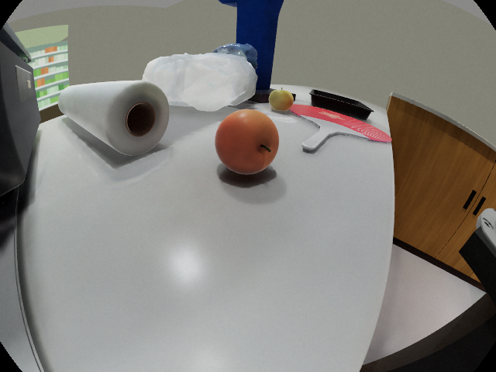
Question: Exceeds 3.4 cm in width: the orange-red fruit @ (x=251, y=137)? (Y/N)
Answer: Y

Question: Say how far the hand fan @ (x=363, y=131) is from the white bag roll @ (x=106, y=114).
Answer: About 38 cm.

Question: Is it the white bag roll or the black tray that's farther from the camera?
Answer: It would be the black tray.

